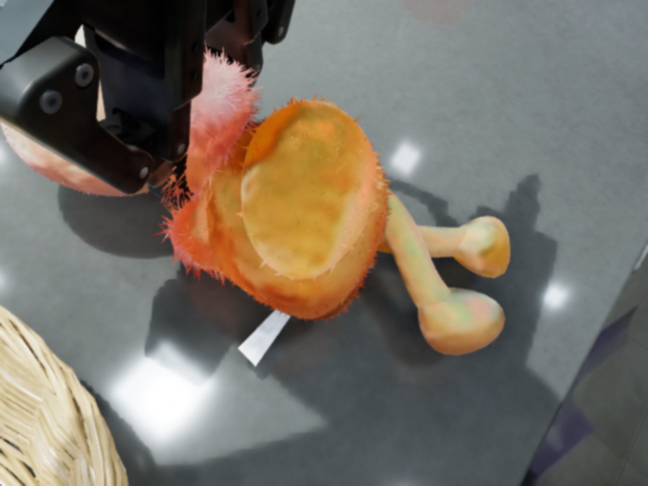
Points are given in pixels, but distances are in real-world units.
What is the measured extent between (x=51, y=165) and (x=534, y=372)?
0.23 m

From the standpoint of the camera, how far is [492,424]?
0.21 meters

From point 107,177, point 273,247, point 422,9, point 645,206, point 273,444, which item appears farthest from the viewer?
point 422,9

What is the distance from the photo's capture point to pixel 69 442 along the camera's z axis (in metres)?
0.15

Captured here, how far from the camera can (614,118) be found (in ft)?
1.05

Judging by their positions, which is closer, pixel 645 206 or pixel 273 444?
pixel 273 444

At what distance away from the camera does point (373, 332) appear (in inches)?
8.83

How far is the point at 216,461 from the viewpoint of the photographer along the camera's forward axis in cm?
18.9

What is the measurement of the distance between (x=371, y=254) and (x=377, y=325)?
5.8 cm

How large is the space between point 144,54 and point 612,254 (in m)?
0.26

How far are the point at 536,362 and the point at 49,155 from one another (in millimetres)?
229

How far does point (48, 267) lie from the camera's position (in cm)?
21.9

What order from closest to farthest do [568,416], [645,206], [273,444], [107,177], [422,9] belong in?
[107,177] < [273,444] < [645,206] < [422,9] < [568,416]

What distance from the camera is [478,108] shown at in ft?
1.01

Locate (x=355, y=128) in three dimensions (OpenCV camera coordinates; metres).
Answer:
(0.012, -0.043, 0.179)

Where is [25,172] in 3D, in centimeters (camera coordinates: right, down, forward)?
(-15.2, -3.6, 24.2)

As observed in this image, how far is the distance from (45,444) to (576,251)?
26.4 centimetres

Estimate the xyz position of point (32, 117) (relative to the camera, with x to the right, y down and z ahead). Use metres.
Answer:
(-0.061, -0.026, 0.099)

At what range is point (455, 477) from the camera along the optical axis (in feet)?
0.65

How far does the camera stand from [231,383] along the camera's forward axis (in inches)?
8.06

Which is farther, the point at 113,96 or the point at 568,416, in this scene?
the point at 568,416

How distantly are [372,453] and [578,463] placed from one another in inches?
45.23
